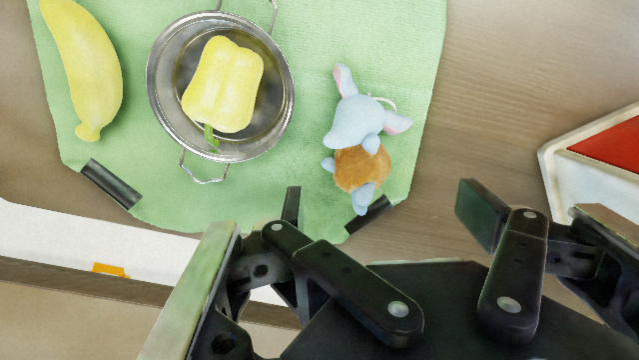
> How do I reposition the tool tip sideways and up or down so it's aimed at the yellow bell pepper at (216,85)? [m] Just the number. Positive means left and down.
0.097, -0.050
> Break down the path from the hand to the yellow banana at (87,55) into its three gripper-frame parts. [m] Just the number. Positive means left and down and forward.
0.181, -0.067, 0.061
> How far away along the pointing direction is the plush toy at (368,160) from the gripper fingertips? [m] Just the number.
0.055
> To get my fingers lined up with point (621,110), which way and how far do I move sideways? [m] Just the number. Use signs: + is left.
-0.223
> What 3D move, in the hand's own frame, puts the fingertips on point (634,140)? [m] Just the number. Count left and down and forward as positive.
-0.205, -0.009, 0.065
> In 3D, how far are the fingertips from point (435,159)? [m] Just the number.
0.125
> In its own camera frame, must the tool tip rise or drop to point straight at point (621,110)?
up
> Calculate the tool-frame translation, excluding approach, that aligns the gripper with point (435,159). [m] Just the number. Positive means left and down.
-0.073, 0.019
